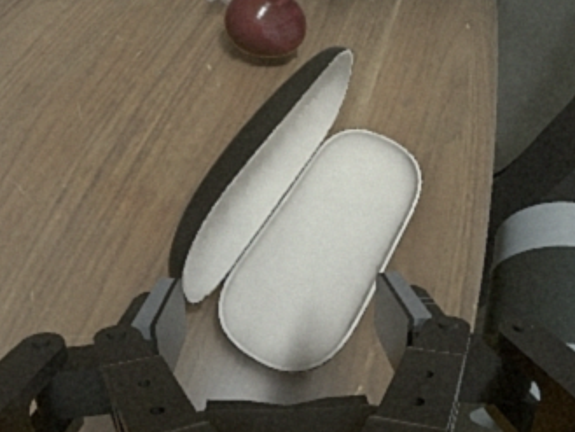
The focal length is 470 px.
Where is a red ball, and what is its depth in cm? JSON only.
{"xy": [280, 32], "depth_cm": 31.0}
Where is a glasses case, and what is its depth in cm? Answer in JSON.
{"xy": [350, 229], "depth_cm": 27.4}
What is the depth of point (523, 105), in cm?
118.2
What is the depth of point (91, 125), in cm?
28.1
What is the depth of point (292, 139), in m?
0.28
